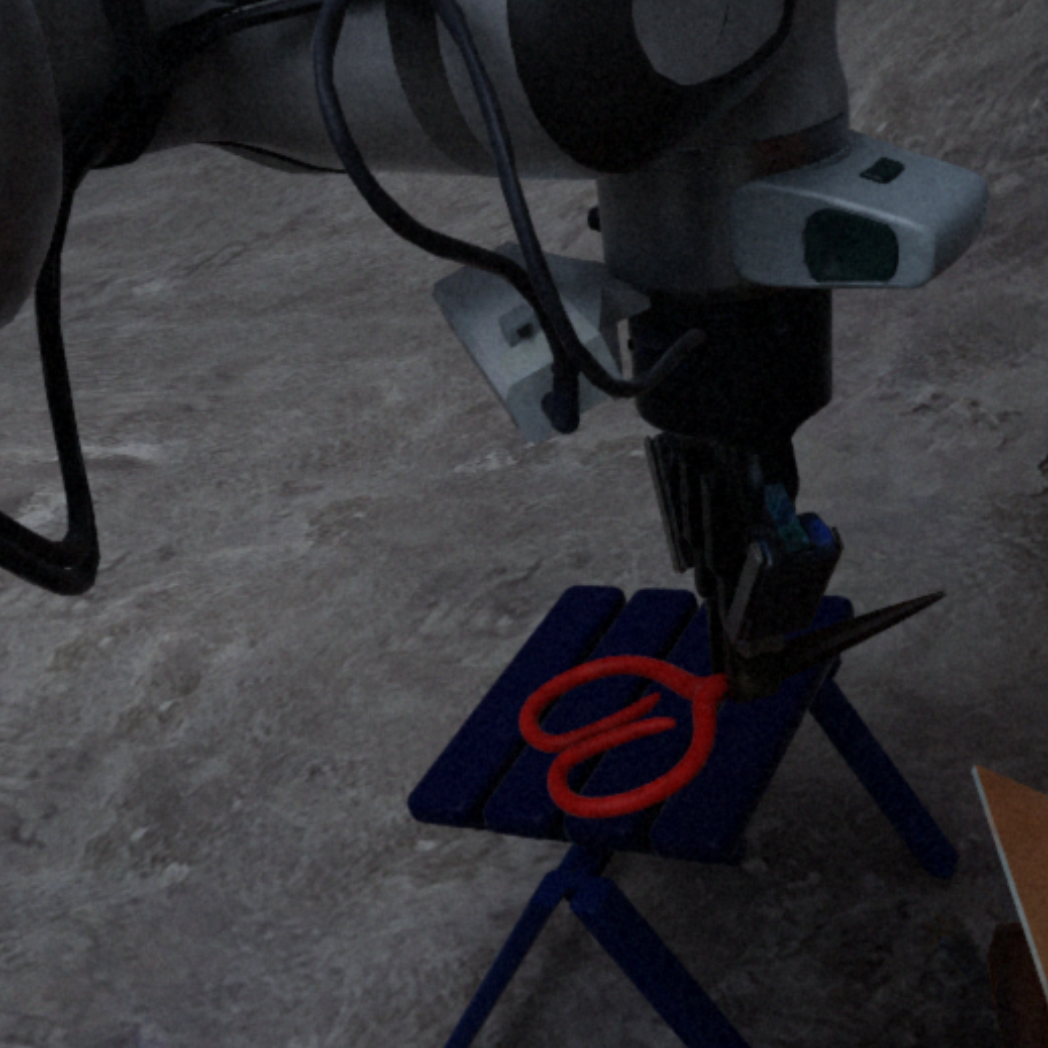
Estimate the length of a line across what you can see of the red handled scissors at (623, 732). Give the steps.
Physical size ≈ 7.6 cm
Edges: (559, 754), (728, 698)
Apparent size = √((728 − 559)² + (754 − 698)²) = 178 px
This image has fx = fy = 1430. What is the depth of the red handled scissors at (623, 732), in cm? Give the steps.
Distance = focal length × physical size / apparent size = 1430 × 7.6 / 178 = 61.1 cm
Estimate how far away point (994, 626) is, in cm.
121.9
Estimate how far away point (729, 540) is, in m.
0.555
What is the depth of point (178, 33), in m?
0.401
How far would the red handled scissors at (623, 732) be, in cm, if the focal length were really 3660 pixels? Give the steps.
Distance = focal length × physical size / apparent size = 3660 × 7.6 / 178 = 156.3 cm
